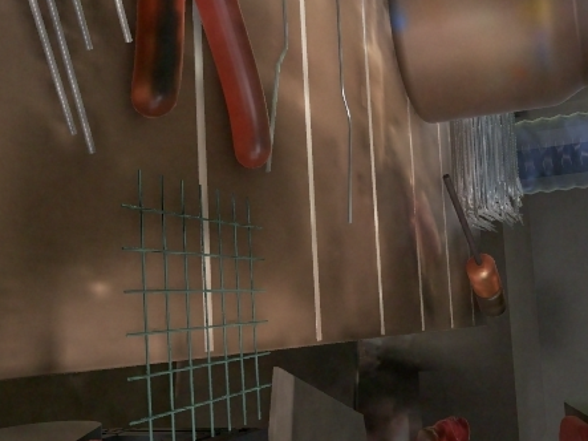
Q1. I need the actual distance from the screwdriver at pixel 486,266 to the red handled pliers at pixel 247,112, not the on-screen one. (in cm) Leave out the unit.
A1. 43

Q2. Tell me how much more distant the screwdriver at pixel 486,266 is than the red handled pliers at pixel 247,112. (in cm) Leave out the unit.
A2. 38

Q3. Identify the one closer to the camera: the surface at 86,253 or the surface at 173,125.
A3. surface at 86,253

Q4. In the actual world, the surface at 109,199 is how far from the surface at 86,253 (cm)? Leave out the unit.
A4. 2

